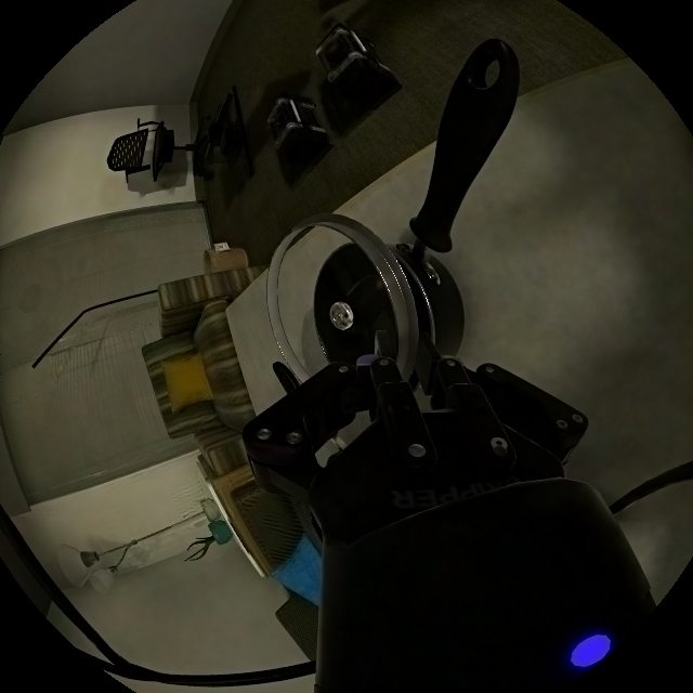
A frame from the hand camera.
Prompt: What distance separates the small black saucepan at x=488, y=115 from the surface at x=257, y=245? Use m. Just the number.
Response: 1.650

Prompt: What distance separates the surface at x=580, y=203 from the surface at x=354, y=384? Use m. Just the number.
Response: 0.204

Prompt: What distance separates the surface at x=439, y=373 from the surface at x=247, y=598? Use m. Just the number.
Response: 1.851

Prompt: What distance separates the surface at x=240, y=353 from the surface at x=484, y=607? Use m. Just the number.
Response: 0.826

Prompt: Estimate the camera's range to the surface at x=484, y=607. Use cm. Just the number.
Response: 2.1

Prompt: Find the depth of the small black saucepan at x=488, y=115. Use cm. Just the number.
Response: 8.5

